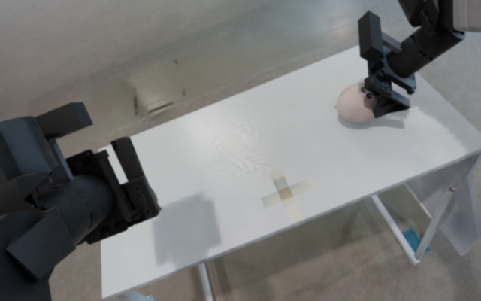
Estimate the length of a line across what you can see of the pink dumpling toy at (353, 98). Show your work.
Actual span ≈ 7.5 cm
Edges: (353, 84), (354, 121)
Apparent span = sqrt((354 - 353)^2 + (121 - 84)^2) = 37 px
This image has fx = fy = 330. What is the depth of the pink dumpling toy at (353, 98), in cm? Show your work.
Depth = focal length * actual span / apparent span = 330 * 7.5 / 37 = 66.9 cm
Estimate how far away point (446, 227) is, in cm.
91.1
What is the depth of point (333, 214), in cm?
139.2
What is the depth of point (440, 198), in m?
0.886
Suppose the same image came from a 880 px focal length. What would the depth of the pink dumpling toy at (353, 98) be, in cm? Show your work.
Depth = focal length * actual span / apparent span = 880 * 7.5 / 37 = 178.4 cm
